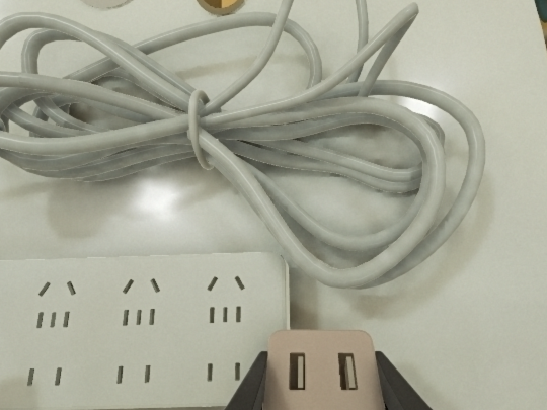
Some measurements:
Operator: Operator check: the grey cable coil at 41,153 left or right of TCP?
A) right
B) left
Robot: B
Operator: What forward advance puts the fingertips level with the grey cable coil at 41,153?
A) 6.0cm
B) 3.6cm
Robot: A
